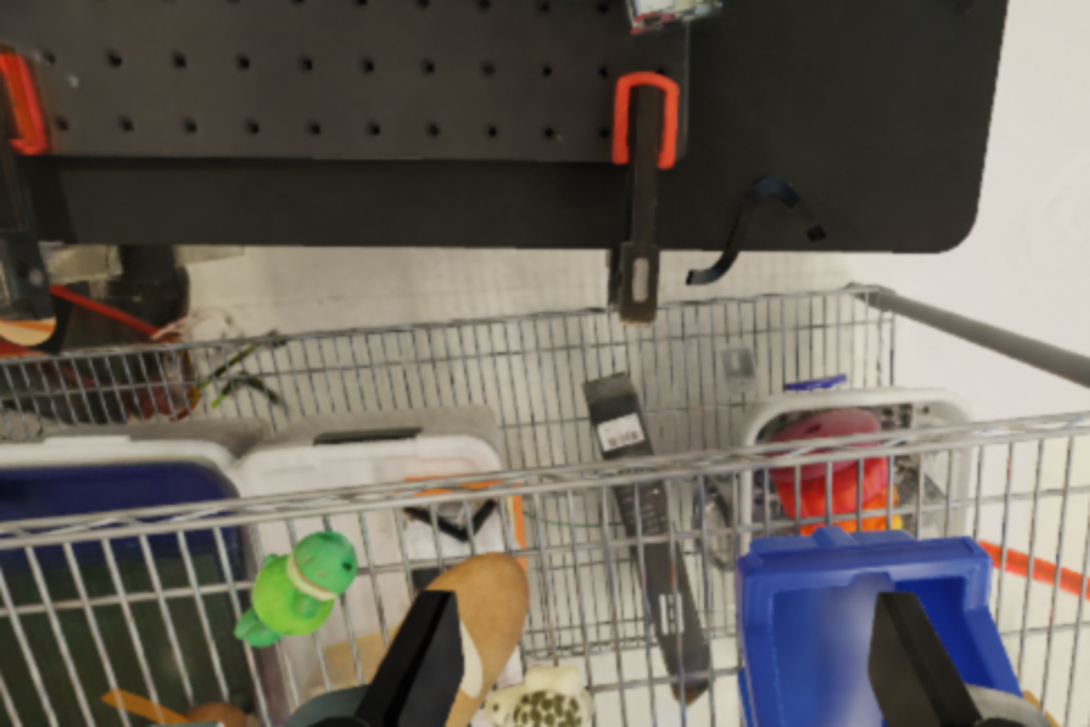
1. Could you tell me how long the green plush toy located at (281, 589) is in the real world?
3.0 inches
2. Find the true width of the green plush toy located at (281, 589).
1.7 inches
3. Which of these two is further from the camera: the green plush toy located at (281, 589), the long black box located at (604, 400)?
the long black box
